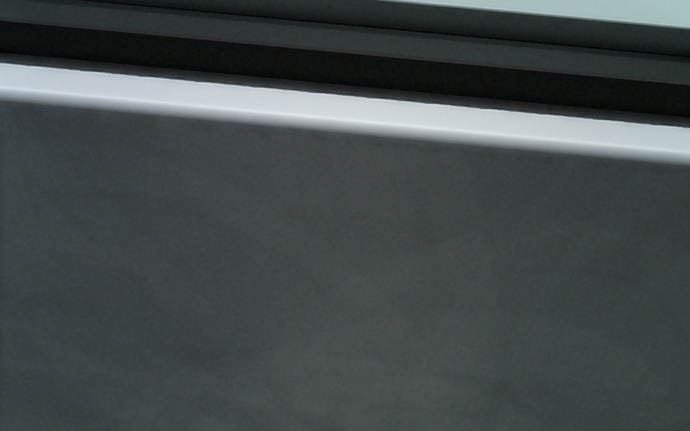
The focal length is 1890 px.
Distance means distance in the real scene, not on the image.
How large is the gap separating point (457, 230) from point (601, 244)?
22 millimetres

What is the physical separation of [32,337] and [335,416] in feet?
0.174

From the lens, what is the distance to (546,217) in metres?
0.279

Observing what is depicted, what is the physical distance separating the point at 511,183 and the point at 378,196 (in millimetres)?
20

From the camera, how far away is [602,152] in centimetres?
26.8

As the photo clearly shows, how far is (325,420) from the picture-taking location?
32.4 cm

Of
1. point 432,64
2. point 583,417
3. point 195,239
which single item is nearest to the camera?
point 432,64

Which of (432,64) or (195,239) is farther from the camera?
(195,239)

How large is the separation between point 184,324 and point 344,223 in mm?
38

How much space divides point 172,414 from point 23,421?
2.7 centimetres

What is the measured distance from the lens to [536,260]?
286 millimetres

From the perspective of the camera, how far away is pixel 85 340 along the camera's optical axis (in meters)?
0.313

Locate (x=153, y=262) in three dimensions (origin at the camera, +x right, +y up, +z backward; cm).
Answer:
(-3.0, -0.7, -29.5)

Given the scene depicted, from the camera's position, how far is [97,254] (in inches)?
11.61

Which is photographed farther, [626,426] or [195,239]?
[626,426]

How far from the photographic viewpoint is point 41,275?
0.300m

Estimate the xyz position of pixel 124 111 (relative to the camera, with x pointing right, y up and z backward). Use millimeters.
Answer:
(-31, 15, -270)

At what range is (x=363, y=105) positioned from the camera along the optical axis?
271 mm

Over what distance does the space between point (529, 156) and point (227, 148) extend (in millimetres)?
44

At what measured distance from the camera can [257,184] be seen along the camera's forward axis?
0.915ft

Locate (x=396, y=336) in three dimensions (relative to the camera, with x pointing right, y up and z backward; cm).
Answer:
(0.8, -1.9, -30.4)

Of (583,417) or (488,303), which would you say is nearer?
(488,303)

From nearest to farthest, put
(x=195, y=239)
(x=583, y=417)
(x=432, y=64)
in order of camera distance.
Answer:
1. (x=432, y=64)
2. (x=195, y=239)
3. (x=583, y=417)
